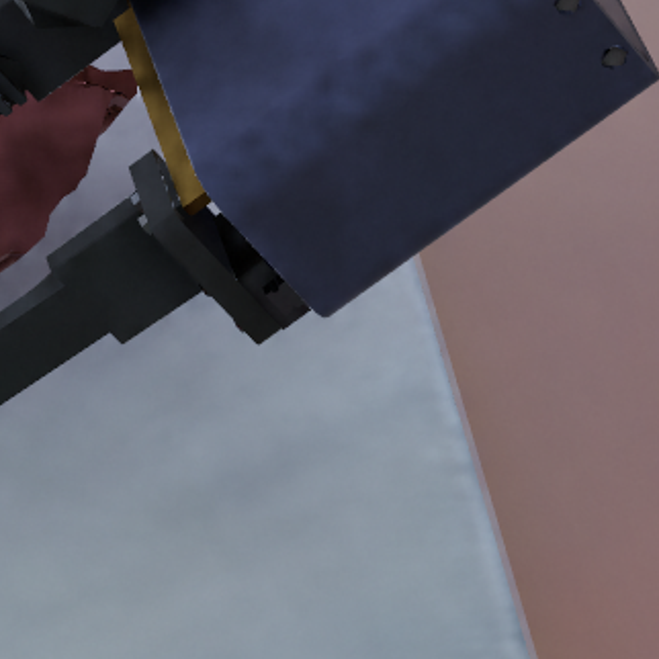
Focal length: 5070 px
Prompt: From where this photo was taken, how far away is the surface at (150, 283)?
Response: 102.1 centimetres, roughly.

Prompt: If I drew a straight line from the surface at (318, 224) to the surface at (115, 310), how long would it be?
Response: I get 5.4 centimetres.

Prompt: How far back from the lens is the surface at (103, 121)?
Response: 127.5 centimetres, roughly.

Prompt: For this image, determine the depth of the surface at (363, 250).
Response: Its depth is about 99.9 centimetres.

